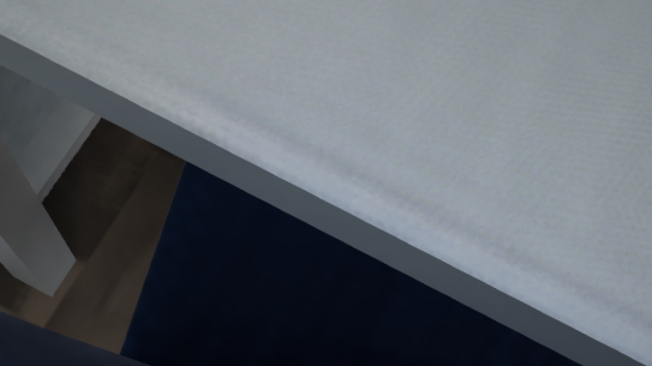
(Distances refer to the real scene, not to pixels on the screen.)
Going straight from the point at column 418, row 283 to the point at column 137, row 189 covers 563 millimeters.
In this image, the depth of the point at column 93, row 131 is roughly 1057 millimeters.
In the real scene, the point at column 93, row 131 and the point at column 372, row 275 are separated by 610 millimeters, point to point.
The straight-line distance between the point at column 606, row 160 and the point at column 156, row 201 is 815 millimeters.
